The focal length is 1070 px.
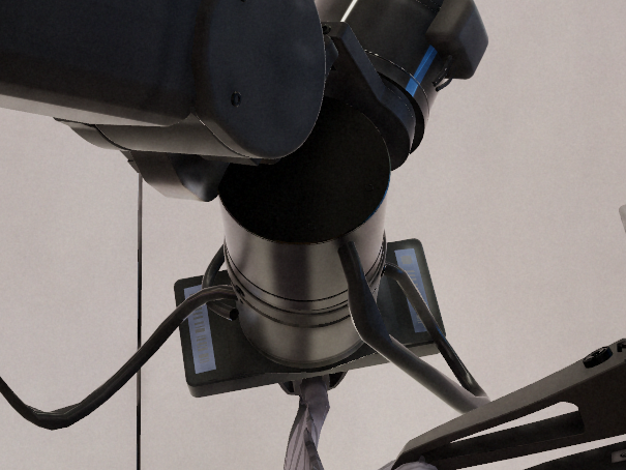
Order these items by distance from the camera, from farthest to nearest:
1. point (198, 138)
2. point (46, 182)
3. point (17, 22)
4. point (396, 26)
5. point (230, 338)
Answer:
point (46, 182) → point (230, 338) → point (396, 26) → point (198, 138) → point (17, 22)

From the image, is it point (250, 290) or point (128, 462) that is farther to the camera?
point (128, 462)

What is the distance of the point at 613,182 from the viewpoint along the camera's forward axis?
2.598 ft

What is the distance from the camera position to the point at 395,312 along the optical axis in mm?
446

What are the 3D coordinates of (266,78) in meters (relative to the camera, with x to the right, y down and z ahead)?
(-0.013, -0.043, 0.295)

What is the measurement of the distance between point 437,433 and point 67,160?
0.531 m

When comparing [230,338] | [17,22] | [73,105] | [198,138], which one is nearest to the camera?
[17,22]

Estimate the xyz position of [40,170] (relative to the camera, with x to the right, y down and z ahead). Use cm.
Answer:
(-19.4, -4.6, 75.8)

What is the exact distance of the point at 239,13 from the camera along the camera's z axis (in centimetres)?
28.2

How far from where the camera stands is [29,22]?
0.226m

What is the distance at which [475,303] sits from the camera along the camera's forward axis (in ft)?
2.620

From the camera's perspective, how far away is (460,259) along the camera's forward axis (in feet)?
2.599

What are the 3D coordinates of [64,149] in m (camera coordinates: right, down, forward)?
(-0.177, -0.061, 0.757)

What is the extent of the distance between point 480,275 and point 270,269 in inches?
18.28

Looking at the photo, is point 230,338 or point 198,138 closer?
point 198,138

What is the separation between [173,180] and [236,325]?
126 mm

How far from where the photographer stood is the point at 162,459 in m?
0.802

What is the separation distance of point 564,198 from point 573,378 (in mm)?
540

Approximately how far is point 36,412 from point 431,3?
8.39 inches

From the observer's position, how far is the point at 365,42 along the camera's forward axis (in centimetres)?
36.8

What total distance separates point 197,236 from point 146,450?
165 mm

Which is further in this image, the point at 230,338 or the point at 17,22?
the point at 230,338

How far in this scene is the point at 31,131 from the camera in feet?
2.472
